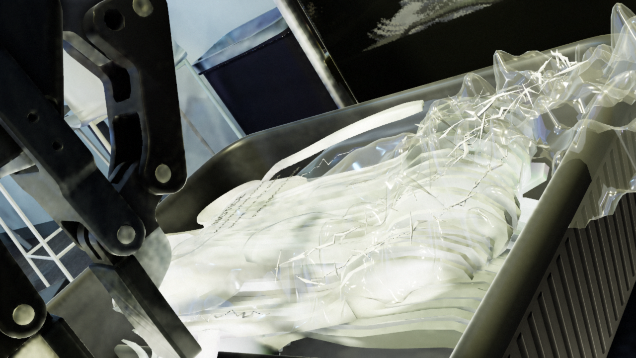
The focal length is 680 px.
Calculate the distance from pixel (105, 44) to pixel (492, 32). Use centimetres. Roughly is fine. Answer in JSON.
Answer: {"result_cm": 18}
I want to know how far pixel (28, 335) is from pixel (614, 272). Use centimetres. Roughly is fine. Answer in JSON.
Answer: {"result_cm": 17}
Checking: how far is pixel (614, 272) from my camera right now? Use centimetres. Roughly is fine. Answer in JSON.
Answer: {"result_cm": 21}
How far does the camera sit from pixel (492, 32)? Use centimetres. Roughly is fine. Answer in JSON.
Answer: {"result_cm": 31}
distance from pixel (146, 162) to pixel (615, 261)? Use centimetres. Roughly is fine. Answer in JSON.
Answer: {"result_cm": 14}
